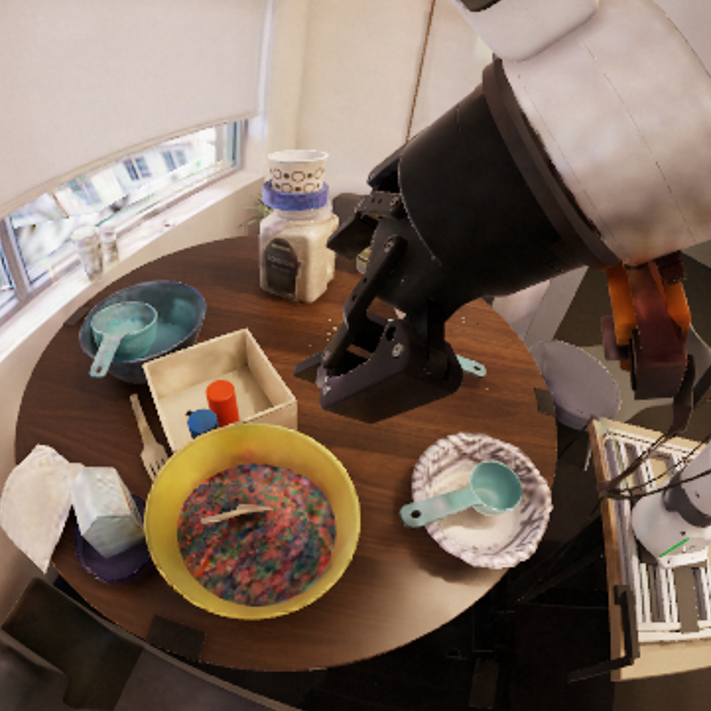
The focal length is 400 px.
In camera coordinates, the point at (x=686, y=542) has a depth of 478 millimetres.
Taking the multicoloured granules @ (x=227, y=568) as the reference, the point at (x=410, y=455) is farther away by 142 millimetres.
Measured from the camera, the white napkin @ (x=38, y=503) is 303 millimetres away.
The distance from the camera to the teal scoop @ (x=505, y=495) comes out to 377 millimetres.
The extra depth of the yellow bowl @ (x=223, y=442) over the point at (x=682, y=390) is 216 millimetres.
Between the clear jar @ (x=284, y=239) and the point at (x=235, y=554), the one closer to the camera is the point at (x=235, y=554).
Given the point at (x=79, y=552) and the point at (x=24, y=442), the farther one from the lens is the point at (x=24, y=442).
